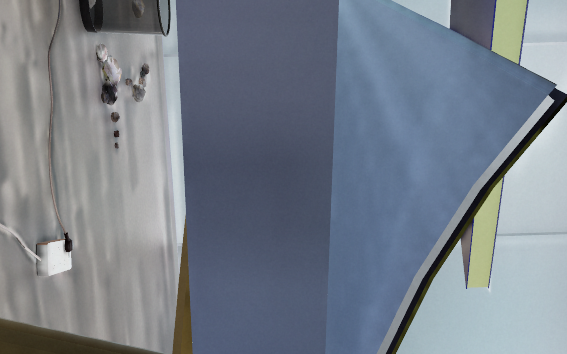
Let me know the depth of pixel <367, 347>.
61 millimetres.
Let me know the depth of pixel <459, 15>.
427 millimetres.
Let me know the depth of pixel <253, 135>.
54 millimetres.
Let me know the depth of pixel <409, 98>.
74 millimetres.
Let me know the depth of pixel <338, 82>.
104 millimetres.
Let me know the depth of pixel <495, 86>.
60 millimetres.
